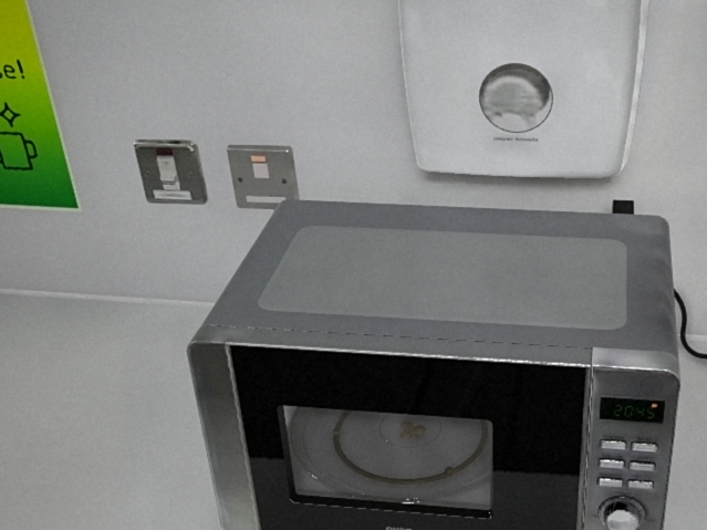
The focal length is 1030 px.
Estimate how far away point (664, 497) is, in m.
0.941
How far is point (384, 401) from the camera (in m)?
0.926
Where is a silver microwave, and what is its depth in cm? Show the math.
Pixel: (484, 371)
Endpoints: (186, 354), (680, 388)
Size in the image = sqrt((680 - 186)**2 + (388 - 354)**2) = 495 px
Real size ~ 43.8 cm
Depth = focal length * real size / size in the image = 1030 * 43.8 / 495 = 91.1 cm
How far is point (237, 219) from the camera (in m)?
1.364
